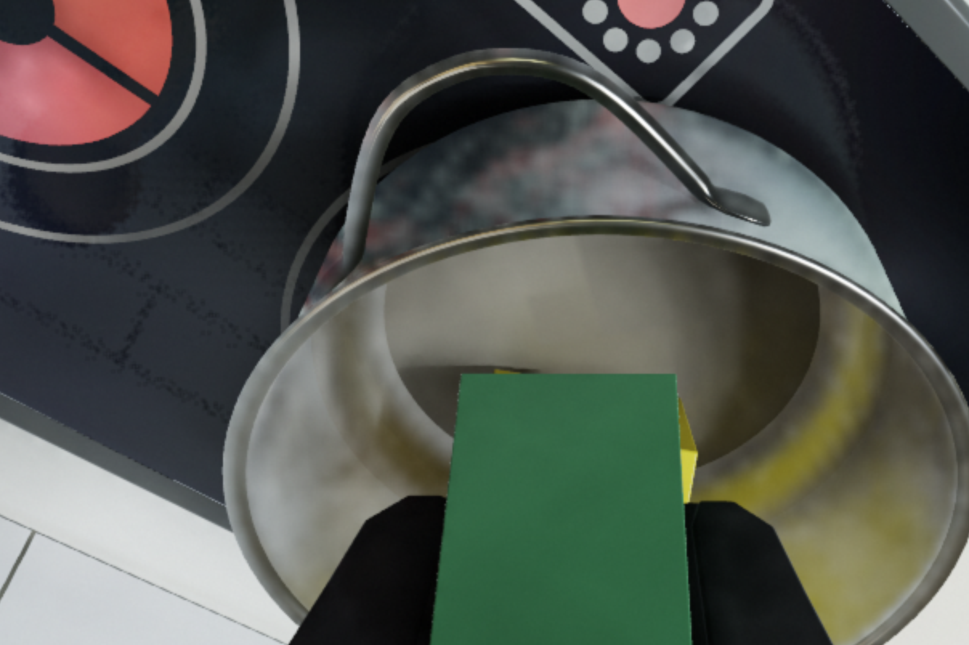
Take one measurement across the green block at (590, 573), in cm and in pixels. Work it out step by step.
Physical span ≈ 2.6 cm
Endpoints: (437, 573), (687, 573)
Span in the image = 687 - 437 = 250 px
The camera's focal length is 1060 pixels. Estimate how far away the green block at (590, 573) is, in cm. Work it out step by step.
Distance = focal length * physical span / span in the image = 1060 * 2.6 / 250 = 11.0 cm
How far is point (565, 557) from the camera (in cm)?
11.2
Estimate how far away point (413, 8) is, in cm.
16.8
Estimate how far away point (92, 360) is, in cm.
21.8
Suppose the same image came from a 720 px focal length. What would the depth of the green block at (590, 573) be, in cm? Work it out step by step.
Distance = focal length * physical span / span in the image = 720 * 2.6 / 250 = 7.5 cm
